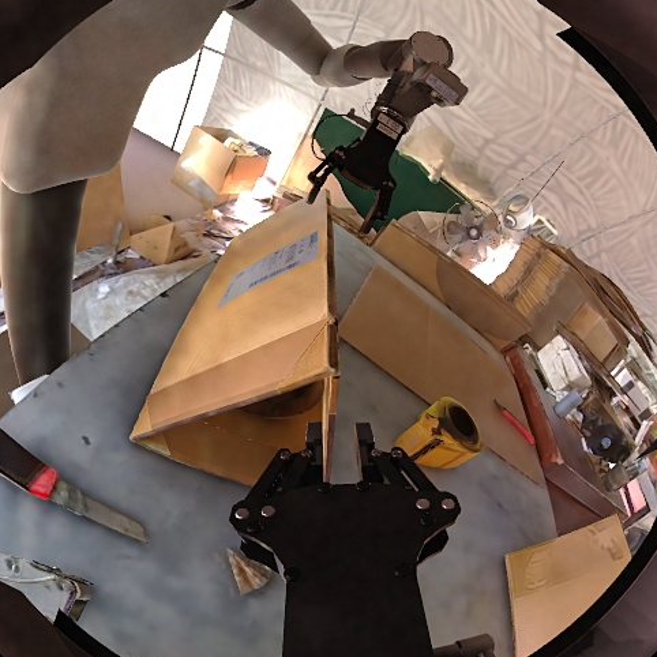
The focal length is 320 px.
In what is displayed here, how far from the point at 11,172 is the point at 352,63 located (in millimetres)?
520

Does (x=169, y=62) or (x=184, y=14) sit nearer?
(x=184, y=14)

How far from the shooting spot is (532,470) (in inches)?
25.05

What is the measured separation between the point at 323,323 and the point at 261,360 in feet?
0.174

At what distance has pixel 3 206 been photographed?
22.6 centimetres

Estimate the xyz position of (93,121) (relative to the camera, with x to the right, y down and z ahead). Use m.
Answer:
(-0.247, -0.213, 0.225)

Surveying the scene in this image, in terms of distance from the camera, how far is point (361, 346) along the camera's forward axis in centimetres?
59.4

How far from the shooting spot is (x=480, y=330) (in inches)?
44.87

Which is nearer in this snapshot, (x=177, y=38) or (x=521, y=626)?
(x=177, y=38)

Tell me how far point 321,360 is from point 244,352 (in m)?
0.084

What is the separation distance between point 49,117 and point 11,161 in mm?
58

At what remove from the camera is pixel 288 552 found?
93 mm

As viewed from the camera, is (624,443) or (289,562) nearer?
(289,562)

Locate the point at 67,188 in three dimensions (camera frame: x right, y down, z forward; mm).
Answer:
(-307, -161, 267)

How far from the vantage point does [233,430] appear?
32.5 centimetres

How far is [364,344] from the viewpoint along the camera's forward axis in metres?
0.606

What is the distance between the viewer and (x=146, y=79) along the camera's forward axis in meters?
0.245
